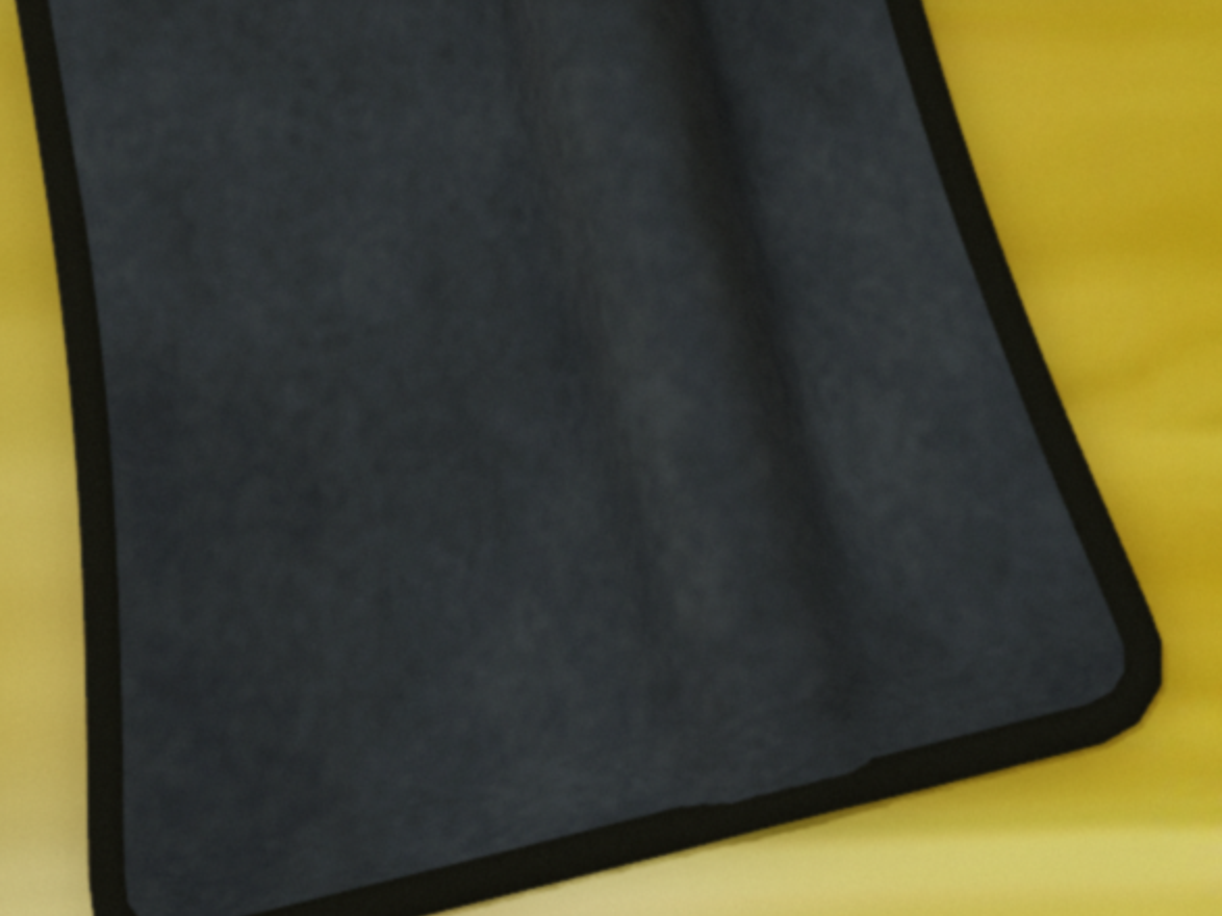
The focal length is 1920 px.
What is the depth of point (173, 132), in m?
0.297
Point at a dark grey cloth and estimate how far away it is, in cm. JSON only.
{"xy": [496, 596], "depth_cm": 28.0}
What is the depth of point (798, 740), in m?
0.271
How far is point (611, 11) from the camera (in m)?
0.283
